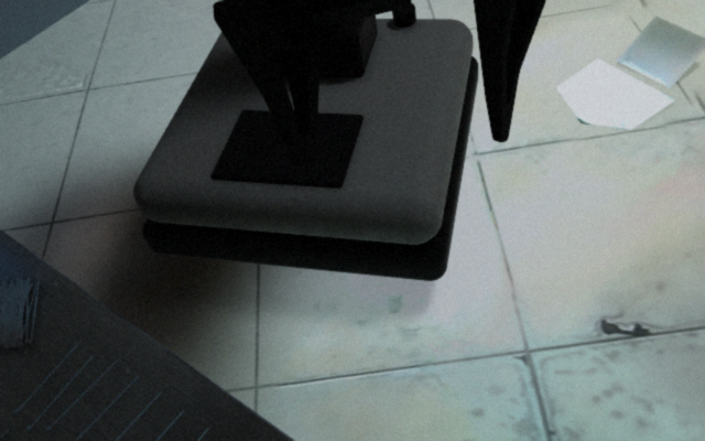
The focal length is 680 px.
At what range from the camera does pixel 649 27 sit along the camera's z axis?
133.7cm

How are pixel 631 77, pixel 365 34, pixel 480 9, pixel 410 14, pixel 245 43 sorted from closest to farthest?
1. pixel 480 9
2. pixel 245 43
3. pixel 365 34
4. pixel 410 14
5. pixel 631 77

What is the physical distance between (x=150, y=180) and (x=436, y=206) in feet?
1.404

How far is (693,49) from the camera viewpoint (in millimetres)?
1283

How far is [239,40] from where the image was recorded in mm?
296

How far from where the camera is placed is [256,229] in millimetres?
1008

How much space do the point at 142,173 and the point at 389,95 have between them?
0.397 metres

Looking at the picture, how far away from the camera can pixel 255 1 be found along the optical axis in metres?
0.294

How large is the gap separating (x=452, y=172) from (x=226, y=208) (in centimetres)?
35.1

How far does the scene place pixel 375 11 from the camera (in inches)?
13.06

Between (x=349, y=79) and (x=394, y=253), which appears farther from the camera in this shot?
(x=349, y=79)

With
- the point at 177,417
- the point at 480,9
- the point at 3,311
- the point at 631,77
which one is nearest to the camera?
the point at 480,9

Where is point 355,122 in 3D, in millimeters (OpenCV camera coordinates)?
(4, -146, 1022)

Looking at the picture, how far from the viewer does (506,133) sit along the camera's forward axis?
27.8cm

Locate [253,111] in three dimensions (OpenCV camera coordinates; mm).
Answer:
(-155, -171, 1073)

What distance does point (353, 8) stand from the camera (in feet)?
1.063

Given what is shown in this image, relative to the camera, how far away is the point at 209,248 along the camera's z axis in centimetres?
105.5

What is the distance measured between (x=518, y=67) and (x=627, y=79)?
113.4cm

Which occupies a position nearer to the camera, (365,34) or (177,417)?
(177,417)

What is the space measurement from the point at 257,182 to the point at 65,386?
36.7 cm

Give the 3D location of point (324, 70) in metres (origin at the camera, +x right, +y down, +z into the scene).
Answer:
(-0.046, -0.244, 1.102)

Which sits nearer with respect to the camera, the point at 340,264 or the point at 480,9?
the point at 480,9

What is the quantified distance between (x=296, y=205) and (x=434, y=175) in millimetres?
197
